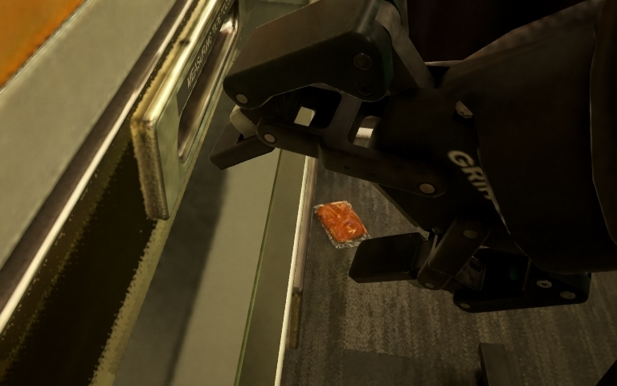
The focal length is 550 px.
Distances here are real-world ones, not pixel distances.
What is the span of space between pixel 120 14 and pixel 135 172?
56 mm

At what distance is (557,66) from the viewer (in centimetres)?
13.2

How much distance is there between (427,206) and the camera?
0.194m

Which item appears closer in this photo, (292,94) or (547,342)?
(292,94)

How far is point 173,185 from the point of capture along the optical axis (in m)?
0.241

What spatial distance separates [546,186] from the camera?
13.4cm

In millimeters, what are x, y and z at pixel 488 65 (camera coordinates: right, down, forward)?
(49, -35, 149)

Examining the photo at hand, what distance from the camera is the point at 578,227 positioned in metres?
0.134

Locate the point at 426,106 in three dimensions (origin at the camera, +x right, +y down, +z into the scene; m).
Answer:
(0.034, -0.025, 0.157)

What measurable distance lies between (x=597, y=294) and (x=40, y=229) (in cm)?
137.9

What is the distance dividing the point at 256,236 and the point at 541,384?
3.117 ft

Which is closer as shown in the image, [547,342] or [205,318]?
[205,318]

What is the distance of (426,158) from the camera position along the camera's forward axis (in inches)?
6.80

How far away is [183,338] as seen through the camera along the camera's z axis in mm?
313

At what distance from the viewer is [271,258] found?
0.262 m

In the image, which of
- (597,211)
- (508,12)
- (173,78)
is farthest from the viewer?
(508,12)

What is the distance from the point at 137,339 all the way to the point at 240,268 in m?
0.077
